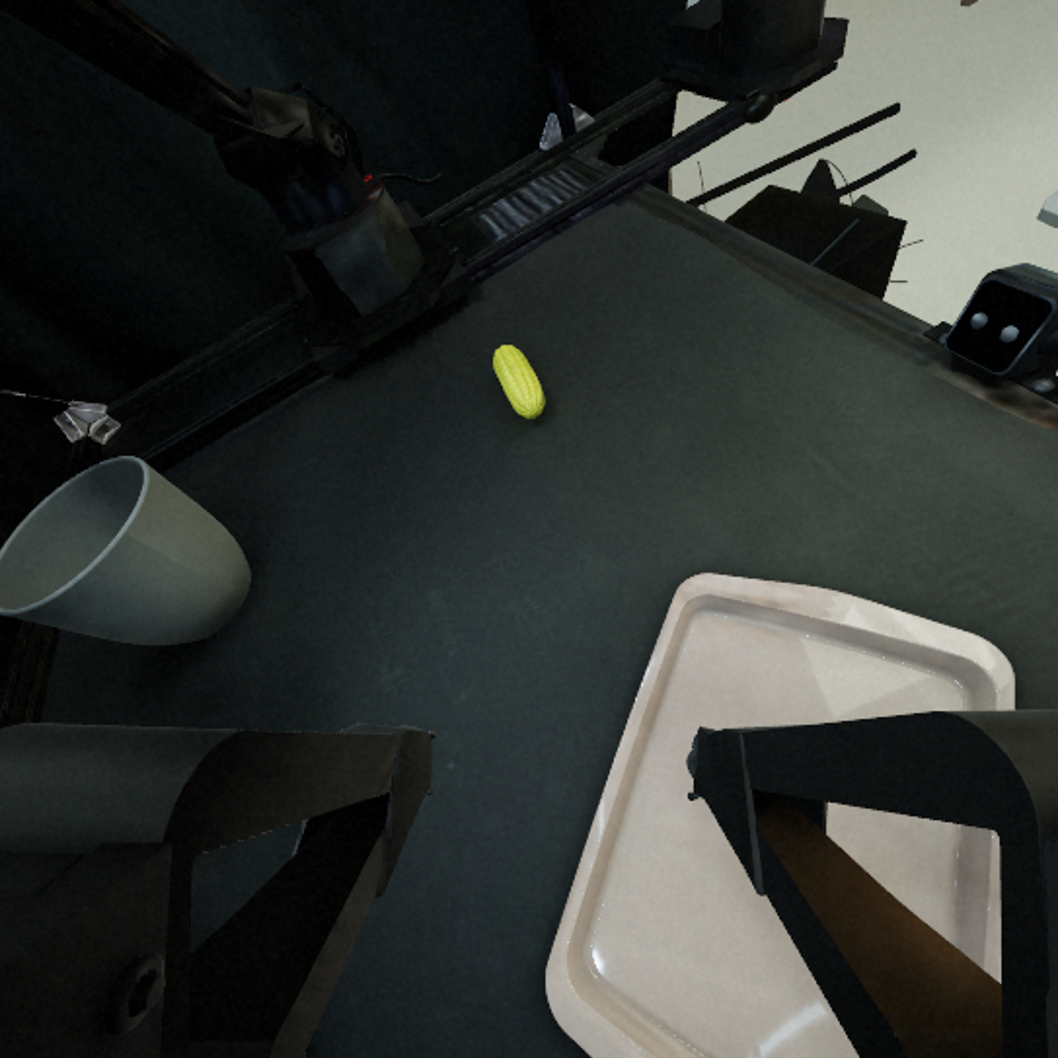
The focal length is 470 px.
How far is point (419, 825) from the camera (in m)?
0.258
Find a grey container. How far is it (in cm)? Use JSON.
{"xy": [156, 552], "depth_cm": 30.9}
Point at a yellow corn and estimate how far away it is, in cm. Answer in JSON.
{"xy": [523, 390], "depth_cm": 36.9}
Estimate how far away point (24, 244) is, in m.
0.506
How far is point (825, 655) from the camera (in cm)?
23.7
